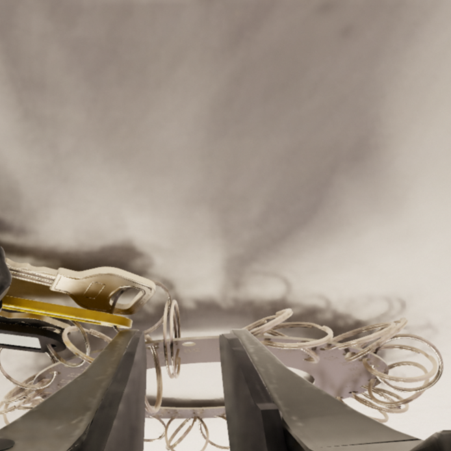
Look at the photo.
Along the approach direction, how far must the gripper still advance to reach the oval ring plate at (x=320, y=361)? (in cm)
1.3 centimeters.
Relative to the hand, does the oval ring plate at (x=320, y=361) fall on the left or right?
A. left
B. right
B. right
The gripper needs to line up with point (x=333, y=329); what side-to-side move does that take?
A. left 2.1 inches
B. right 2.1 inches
B. right 2.1 inches
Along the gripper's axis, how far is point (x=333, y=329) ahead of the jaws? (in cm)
2.2 centimeters.
